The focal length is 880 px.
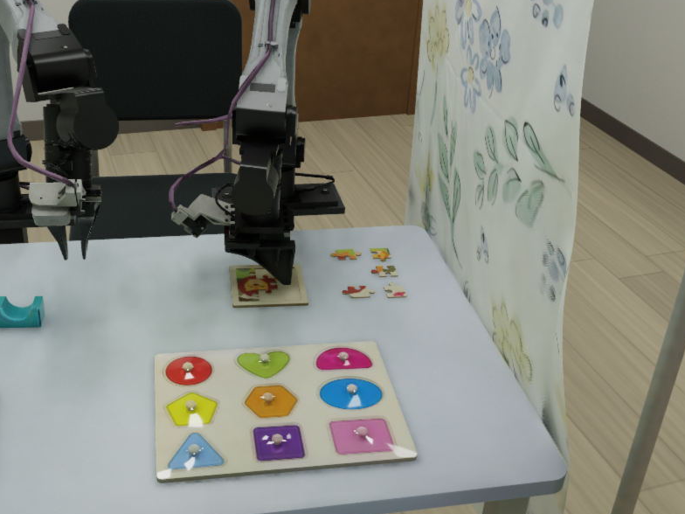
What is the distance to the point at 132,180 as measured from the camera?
2214 millimetres

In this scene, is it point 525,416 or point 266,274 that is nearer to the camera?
point 525,416

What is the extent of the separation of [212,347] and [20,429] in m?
0.268

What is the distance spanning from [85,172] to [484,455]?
607mm

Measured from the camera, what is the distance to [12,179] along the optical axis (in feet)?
4.652

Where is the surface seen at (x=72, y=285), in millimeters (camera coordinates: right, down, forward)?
(-397, 42, 1291)

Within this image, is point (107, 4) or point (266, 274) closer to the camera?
point (266, 274)

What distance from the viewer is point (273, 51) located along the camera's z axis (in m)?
1.204

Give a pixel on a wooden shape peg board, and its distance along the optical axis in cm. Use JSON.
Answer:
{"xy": [321, 406], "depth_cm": 108.0}

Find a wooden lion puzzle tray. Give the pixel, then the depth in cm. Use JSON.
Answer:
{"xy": [295, 296], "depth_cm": 130.1}

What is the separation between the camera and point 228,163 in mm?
2299

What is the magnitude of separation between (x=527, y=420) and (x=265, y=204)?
433mm

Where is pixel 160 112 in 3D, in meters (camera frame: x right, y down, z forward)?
(-0.452, -0.358, 2.171)

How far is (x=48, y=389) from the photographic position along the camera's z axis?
109.1 centimetres

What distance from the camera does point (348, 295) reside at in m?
1.317

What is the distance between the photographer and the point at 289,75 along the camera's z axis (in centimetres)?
138.7

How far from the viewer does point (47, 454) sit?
99.7cm

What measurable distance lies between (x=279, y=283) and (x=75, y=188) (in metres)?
0.386

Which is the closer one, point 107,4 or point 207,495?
point 207,495
